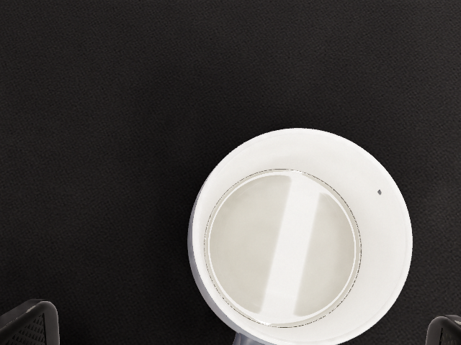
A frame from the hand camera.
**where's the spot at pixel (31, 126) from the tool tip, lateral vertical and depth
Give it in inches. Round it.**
5 inches to the left / 1 inch up / 6 inches forward.

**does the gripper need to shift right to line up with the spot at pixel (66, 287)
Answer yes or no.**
No.

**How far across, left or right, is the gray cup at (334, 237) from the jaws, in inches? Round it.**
2 inches to the right.

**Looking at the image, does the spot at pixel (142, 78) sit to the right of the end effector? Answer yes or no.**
No.

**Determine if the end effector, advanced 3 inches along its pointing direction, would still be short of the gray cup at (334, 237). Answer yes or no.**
Yes.

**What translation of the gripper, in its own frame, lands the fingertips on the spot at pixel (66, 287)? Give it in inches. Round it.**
The fingertips will meet the spot at pixel (66, 287) after a gripper-frame move of 4 inches to the left, 2 inches down and 4 inches forward.

